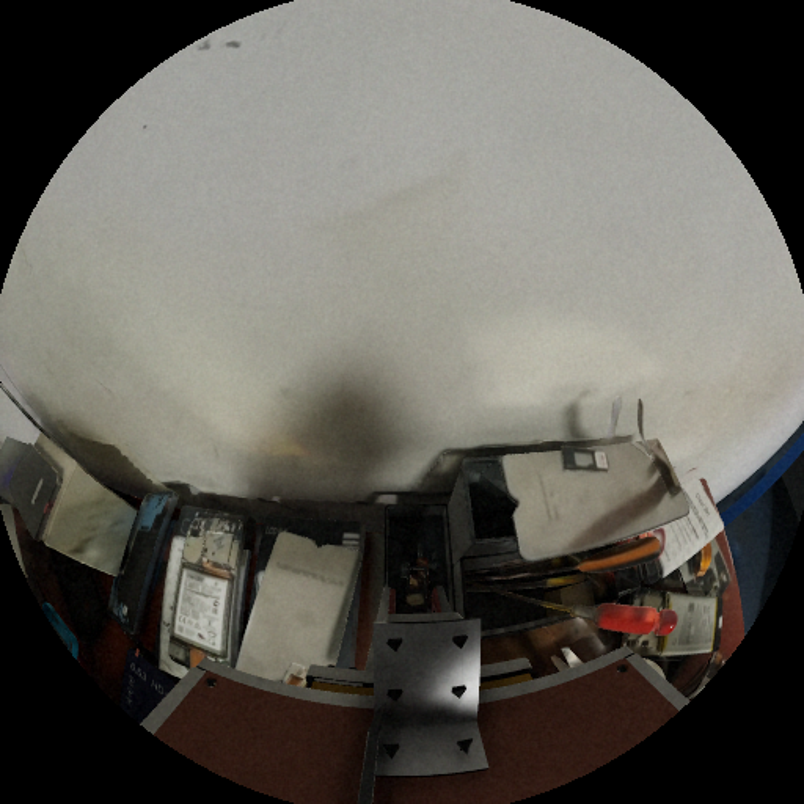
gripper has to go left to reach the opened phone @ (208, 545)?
Yes

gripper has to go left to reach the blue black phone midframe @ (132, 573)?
Yes

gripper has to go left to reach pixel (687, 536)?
No

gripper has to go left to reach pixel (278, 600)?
Yes

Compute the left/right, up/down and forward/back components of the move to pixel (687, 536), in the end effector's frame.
Right by 0.284 m / down by 0.019 m / forward by 0.027 m

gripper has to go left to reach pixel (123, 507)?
Yes

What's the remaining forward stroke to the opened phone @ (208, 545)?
0.047 m

